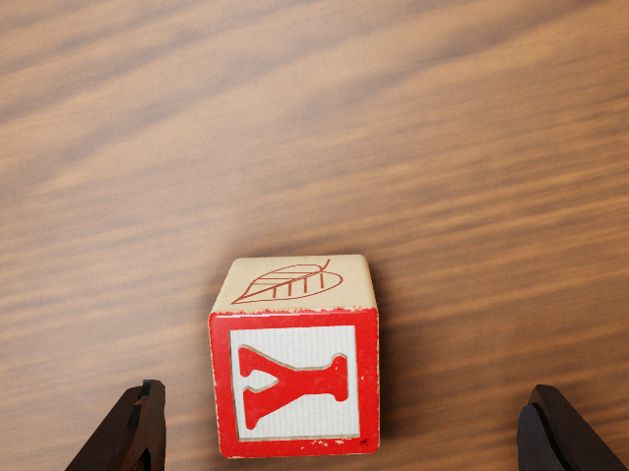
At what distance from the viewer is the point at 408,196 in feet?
0.430

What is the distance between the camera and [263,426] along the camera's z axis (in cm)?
11.3

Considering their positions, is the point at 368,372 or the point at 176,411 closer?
the point at 368,372

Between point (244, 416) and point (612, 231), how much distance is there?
0.088 meters

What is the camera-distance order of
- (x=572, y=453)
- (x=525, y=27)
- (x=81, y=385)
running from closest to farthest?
(x=572, y=453) < (x=525, y=27) < (x=81, y=385)

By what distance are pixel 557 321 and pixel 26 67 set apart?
127 mm

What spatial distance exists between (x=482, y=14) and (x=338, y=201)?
0.157ft

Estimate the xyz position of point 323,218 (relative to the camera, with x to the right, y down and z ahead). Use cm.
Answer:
(0.2, -0.4, 13.3)

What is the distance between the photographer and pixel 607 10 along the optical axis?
120mm

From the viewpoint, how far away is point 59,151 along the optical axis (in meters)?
0.130

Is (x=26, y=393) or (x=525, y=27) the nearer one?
(x=525, y=27)

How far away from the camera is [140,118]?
0.418 feet

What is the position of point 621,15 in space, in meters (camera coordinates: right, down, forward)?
(0.062, -0.044, 0.120)

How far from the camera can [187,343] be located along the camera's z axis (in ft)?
0.465

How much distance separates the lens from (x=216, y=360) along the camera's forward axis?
0.108 m

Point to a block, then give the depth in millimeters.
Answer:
[272,392], 110 millimeters

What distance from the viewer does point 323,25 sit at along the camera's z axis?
0.122m

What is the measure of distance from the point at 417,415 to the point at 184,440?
2.22 inches
